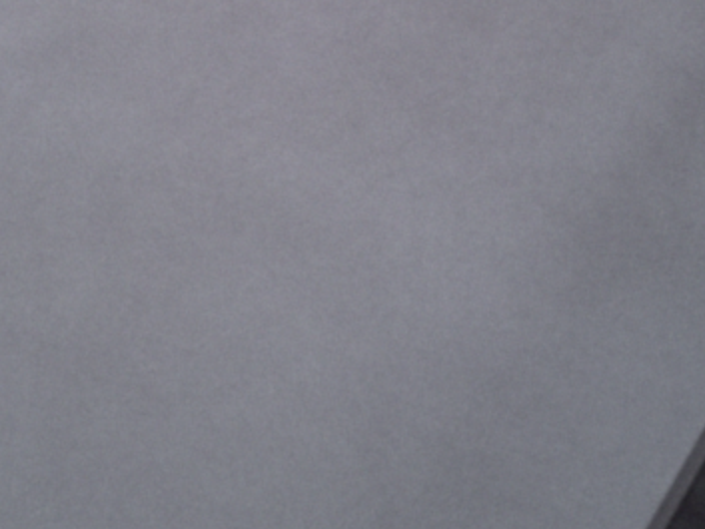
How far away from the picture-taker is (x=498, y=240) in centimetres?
83.7

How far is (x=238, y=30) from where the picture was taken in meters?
0.856

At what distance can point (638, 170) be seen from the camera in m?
0.846

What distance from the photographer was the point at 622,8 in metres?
0.865

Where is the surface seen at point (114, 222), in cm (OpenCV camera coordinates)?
(-4.0, -0.7, 83.3)

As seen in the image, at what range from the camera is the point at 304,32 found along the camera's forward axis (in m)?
0.857

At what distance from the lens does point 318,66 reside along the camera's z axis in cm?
85.4

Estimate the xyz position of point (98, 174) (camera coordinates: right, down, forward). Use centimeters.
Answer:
(-4.3, -1.5, 83.8)

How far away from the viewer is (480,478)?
2.662 feet

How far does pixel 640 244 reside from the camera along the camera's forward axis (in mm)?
838

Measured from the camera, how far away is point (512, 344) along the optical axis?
826 millimetres

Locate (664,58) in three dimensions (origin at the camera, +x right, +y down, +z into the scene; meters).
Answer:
(0.053, -0.035, 0.859)
